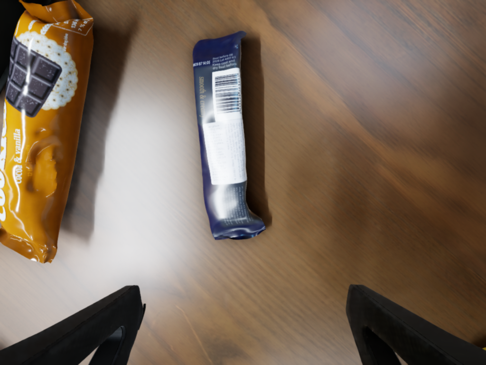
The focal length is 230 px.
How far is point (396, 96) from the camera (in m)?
0.153
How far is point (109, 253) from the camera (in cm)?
19.7
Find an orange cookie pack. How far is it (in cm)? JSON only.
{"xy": [48, 45], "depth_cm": 13.7}
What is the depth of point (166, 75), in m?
0.170
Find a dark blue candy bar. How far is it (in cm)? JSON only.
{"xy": [228, 174], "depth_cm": 15.2}
